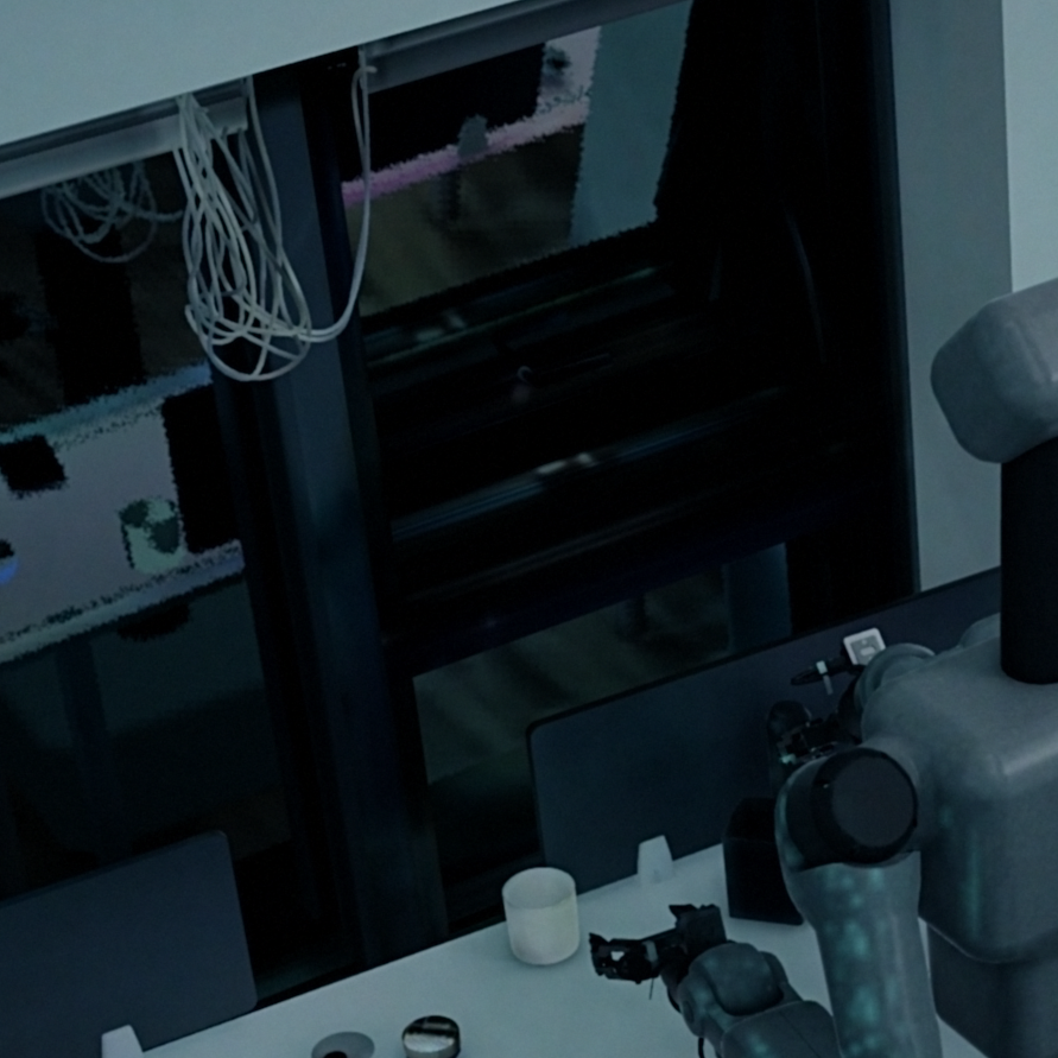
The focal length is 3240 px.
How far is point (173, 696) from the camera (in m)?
3.911
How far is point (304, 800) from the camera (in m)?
4.072
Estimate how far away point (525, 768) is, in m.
4.239
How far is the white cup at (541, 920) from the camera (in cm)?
364.1
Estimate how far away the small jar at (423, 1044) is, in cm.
340.8
